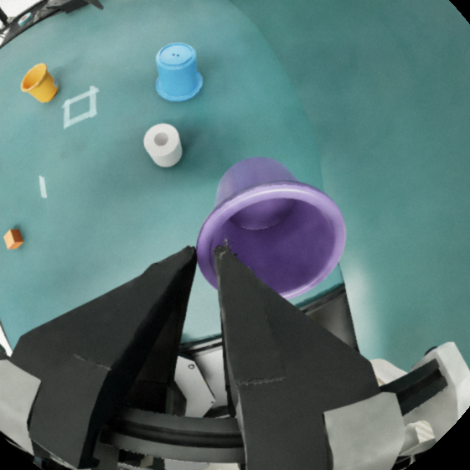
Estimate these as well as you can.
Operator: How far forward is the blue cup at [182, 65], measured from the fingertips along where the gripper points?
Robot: 214mm
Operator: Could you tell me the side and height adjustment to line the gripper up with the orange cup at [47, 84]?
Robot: left 292mm; up 143mm
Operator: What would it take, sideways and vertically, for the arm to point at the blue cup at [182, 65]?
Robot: left 44mm; up 118mm
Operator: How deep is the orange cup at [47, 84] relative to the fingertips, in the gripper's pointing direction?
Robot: 234mm
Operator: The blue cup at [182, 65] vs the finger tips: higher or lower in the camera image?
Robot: higher
